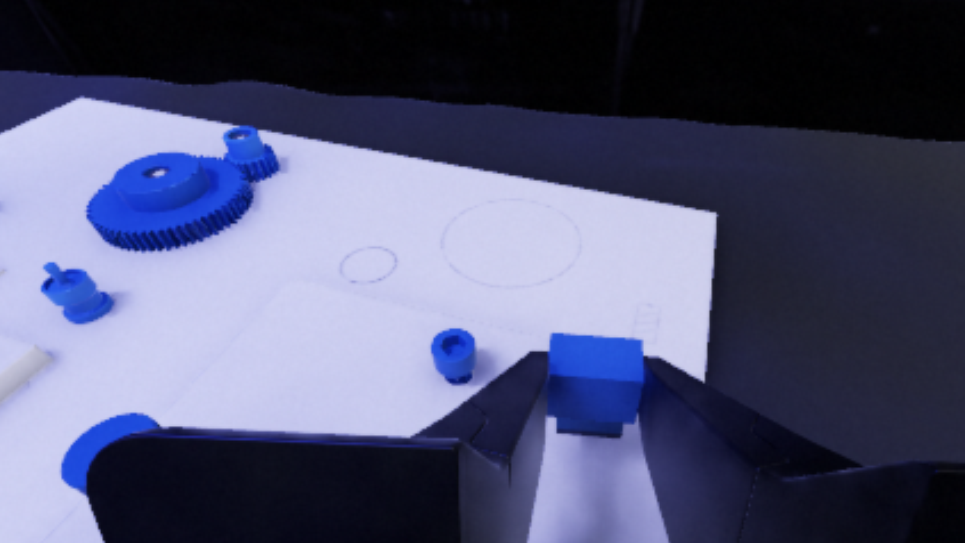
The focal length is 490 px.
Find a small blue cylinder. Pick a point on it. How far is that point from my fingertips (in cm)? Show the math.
Where the fingertips would meet: at (585, 376), depth ≈ 11.2 cm
Small blue cylinder: at (455, 350), depth ≈ 14.6 cm
Forward = object depth - fingertip depth = 14.6 - 11.2 = 3.4 cm
Right of the fingertips ≈ -3.6 cm
Down from the fingertips ≈ -0.3 cm
Straight-line distance = √(forward² + right² + down²) = √(3.4² + (-3.6)² + (-0.3)²) = 5.0 cm
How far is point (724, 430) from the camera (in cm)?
7.0
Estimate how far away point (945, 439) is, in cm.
16.5
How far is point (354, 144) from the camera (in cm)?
28.3
